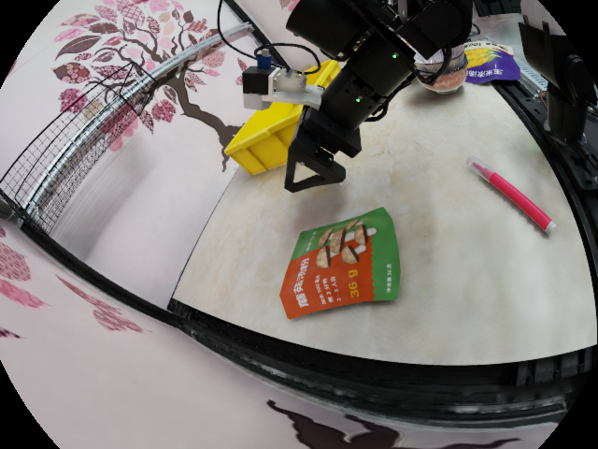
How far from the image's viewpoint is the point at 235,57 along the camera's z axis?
782 millimetres

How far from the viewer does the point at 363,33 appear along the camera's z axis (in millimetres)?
146

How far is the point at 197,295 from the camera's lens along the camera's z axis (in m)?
0.404

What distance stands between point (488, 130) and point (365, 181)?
209 millimetres

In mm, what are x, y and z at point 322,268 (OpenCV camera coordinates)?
(28, 52, 259)

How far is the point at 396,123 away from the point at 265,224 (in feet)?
0.981

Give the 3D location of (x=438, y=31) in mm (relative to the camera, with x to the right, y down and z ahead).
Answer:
(107, -147, 103)

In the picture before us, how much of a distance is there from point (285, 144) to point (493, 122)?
1.271 ft

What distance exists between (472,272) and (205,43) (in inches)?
38.83

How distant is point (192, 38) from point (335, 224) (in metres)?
0.892

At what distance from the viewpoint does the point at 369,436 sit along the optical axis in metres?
0.126

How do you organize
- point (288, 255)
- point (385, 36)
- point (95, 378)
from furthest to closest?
point (288, 255) → point (385, 36) → point (95, 378)

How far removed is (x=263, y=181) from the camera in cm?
50.9

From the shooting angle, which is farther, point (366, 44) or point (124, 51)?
point (124, 51)

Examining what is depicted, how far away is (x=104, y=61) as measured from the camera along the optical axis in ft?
1.131

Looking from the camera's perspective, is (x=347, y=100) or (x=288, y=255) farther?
(x=288, y=255)

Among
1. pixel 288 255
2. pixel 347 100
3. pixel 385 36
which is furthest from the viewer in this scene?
pixel 288 255

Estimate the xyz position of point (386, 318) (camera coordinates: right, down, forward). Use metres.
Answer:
(0.083, 0.090, 0.192)

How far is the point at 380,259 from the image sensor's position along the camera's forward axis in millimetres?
225

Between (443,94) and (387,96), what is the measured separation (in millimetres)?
246

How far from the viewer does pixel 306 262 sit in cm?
28.6

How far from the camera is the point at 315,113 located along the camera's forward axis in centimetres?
20.9

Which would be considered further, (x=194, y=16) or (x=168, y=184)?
(x=194, y=16)
